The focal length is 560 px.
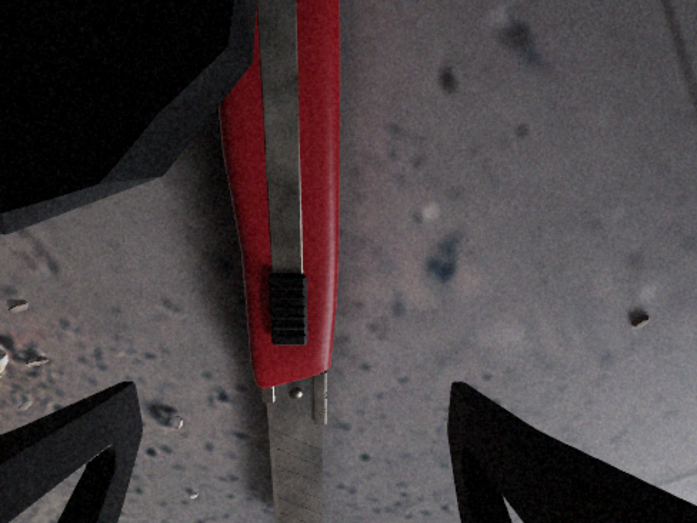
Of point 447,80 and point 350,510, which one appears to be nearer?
point 447,80

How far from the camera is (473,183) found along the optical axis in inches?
6.49

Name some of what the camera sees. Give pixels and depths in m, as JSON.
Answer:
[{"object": "red utility knife", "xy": [286, 180], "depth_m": 0.147}]

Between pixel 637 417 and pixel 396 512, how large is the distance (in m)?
0.106

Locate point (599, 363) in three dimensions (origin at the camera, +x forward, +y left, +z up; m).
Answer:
(0.200, -0.089, -0.036)

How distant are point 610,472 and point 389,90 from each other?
109 mm

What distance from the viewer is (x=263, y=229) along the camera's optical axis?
0.155m

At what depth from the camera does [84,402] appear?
0.351ft

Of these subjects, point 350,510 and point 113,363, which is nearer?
point 113,363

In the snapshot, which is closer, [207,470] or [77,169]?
[77,169]

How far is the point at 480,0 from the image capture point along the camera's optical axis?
0.459 feet

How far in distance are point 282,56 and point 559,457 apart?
10.2cm

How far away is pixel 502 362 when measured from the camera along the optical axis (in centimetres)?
20.0

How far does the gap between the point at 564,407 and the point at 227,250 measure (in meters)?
0.137

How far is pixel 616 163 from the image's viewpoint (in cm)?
16.2

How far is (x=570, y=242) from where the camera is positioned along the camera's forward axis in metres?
0.175

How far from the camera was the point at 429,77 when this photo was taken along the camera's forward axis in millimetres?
150

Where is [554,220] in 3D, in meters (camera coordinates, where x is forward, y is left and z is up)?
(0.171, -0.062, 0.012)
